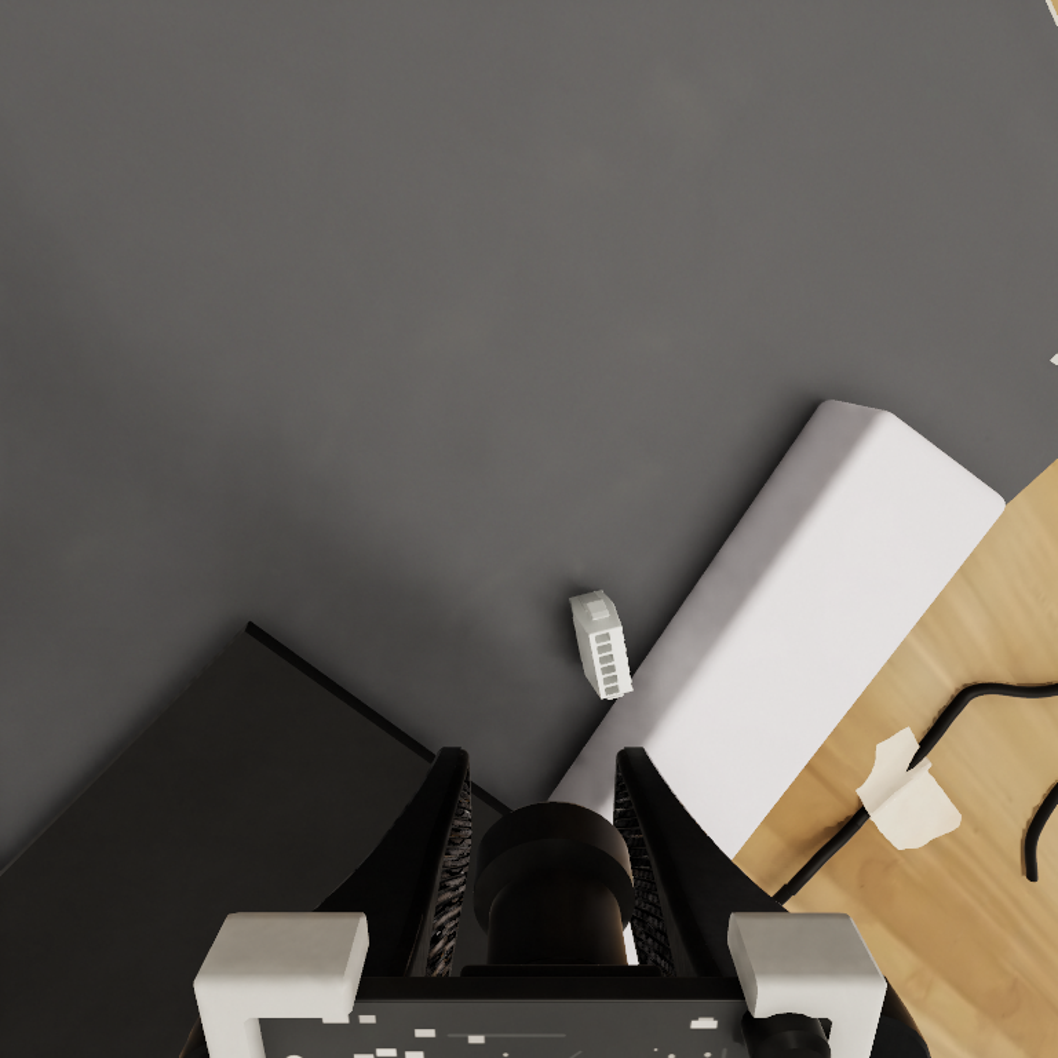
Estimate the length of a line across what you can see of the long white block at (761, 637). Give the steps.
True size ≈ 5.9 cm
Edges: (694, 588), (851, 705)
Size in pixels = √((851 - 694)² + (705 - 588)²) = 196 px
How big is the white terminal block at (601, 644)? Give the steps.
True size ≈ 3.2 cm
Edges: (591, 592), (612, 698)
Size in pixels = √((612 - 591)² + (698 - 592)²) = 108 px
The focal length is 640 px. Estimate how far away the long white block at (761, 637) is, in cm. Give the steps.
Distance from the camera = focal length × true size / size in pixels = 640 × 5.9 / 196 = 19.3 cm
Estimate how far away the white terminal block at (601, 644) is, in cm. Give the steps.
Distance from the camera = focal length × true size / size in pixels = 640 × 3.2 / 108 = 19.0 cm
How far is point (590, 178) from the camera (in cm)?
16.4
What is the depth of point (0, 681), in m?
0.178
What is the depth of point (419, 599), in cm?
19.3
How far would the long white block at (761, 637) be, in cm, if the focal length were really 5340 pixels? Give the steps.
Distance from the camera = focal length × true size / size in pixels = 5340 × 5.9 / 196 = 160.7 cm
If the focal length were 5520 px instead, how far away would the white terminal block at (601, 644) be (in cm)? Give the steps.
Distance from the camera = focal length × true size / size in pixels = 5520 × 3.2 / 108 = 163.6 cm
